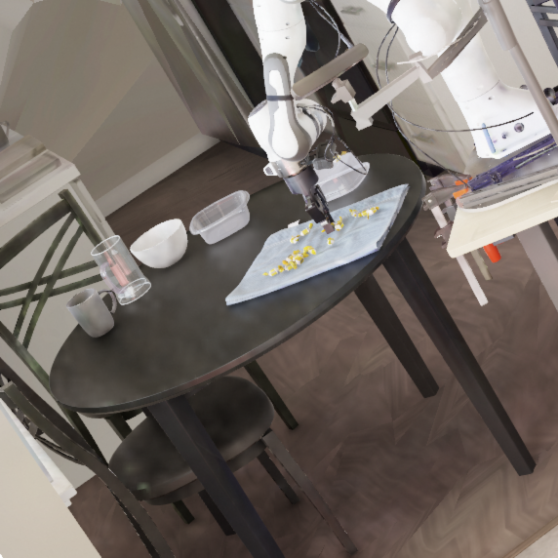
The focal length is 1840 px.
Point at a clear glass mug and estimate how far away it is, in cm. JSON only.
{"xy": [111, 260], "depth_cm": 478.1}
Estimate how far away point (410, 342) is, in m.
5.171
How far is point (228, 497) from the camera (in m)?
4.327
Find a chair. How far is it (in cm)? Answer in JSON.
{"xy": [33, 227], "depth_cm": 557.7}
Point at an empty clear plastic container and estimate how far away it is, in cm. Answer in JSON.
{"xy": [228, 210], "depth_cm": 499.6}
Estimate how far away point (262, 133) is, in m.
4.357
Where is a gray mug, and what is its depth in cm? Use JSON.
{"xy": [88, 298], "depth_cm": 466.2}
